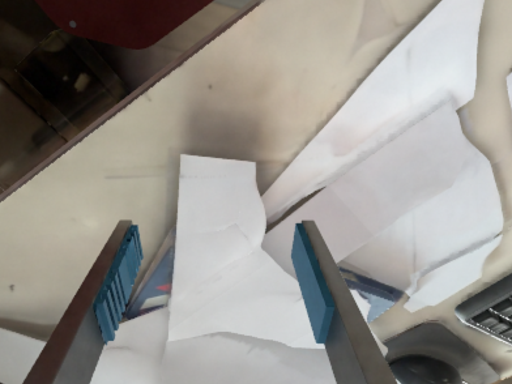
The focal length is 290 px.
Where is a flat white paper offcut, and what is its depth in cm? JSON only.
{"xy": [422, 233], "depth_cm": 21.2}
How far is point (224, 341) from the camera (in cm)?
24.5
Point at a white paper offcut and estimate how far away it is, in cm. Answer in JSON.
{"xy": [217, 260], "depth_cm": 19.5}
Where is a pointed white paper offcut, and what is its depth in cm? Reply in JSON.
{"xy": [448, 28], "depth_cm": 13.5}
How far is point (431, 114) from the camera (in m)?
0.16
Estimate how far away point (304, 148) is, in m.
0.17
